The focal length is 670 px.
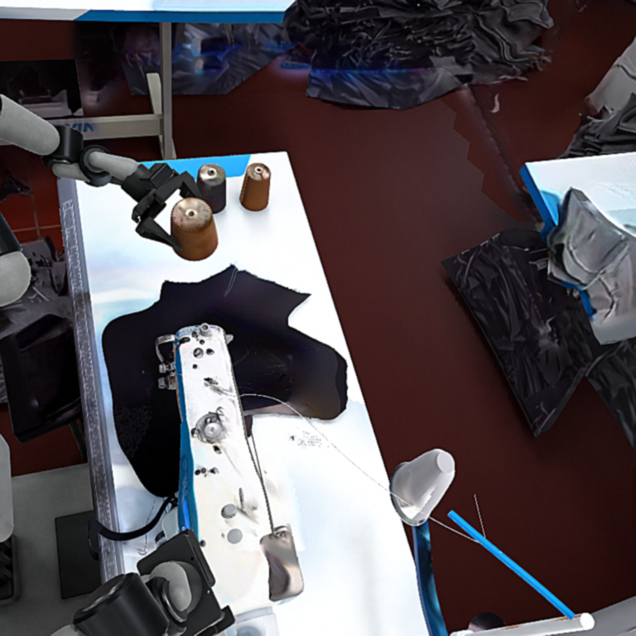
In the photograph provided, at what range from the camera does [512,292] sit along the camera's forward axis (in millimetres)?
2310

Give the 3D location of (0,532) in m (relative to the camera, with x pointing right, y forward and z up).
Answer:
(-0.481, 1.012, -0.325)

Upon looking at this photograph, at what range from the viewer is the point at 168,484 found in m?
1.22

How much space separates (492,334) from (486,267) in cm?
23.9

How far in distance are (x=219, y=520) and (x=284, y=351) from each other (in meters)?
0.46

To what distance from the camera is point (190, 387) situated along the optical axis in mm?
1084

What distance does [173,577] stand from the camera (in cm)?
65.7

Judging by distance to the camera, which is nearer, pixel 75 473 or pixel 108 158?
pixel 108 158

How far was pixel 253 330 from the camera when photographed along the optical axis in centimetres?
139.6

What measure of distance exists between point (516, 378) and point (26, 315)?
159.4 centimetres

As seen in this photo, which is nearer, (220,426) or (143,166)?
(220,426)

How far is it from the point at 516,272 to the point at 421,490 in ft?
4.78

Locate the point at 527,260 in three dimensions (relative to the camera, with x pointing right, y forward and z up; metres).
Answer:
(0.712, 2.277, 0.196)

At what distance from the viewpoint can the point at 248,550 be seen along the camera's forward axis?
980 mm

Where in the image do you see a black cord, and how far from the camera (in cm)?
(118, 537), 114.5 cm

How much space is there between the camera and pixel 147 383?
130.2cm

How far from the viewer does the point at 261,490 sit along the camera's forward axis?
1.03 meters

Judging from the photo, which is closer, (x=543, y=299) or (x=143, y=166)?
(x=143, y=166)

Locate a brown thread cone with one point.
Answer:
(195, 245)
